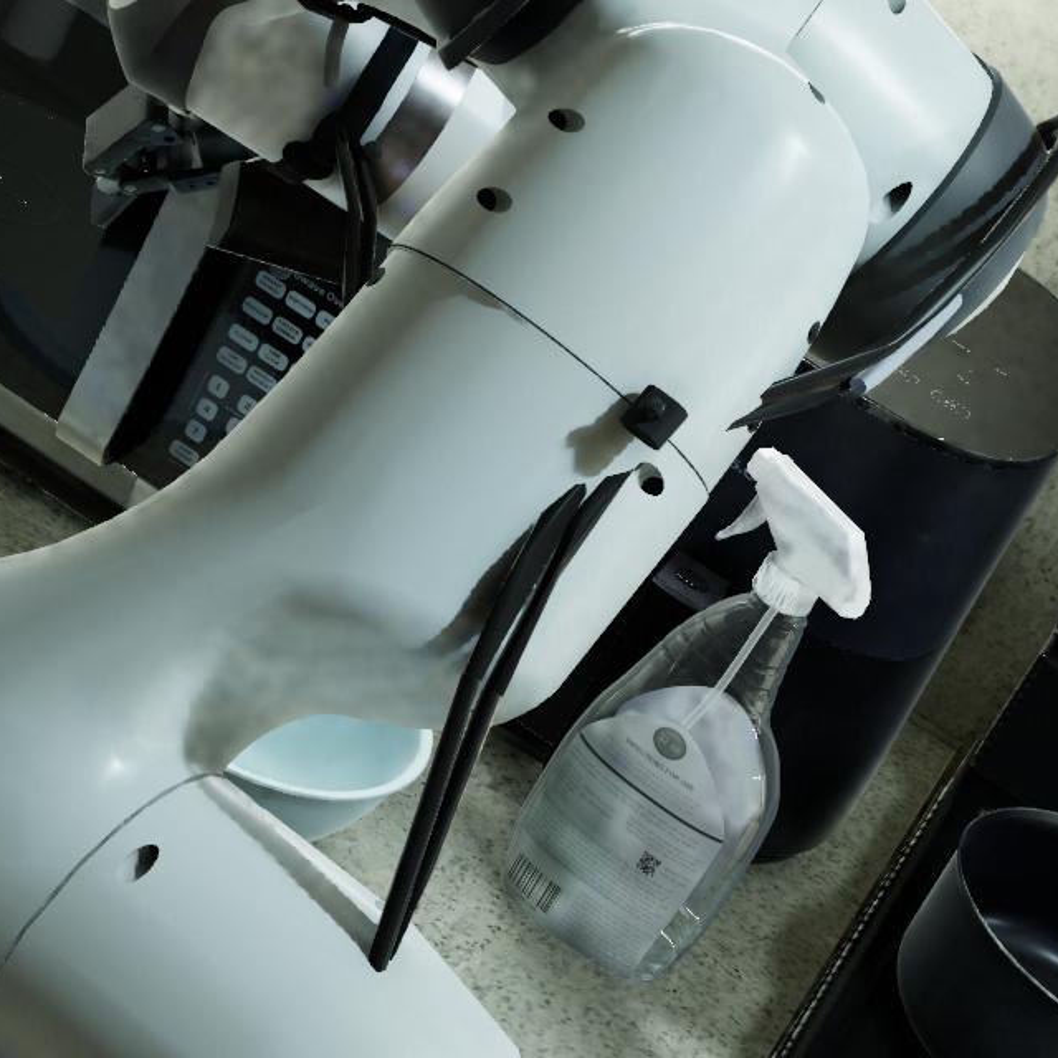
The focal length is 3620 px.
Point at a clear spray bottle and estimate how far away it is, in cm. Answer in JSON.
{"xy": [700, 734], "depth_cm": 180.5}
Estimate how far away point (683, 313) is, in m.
0.946
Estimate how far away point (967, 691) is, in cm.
223.3
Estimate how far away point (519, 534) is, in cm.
93.6
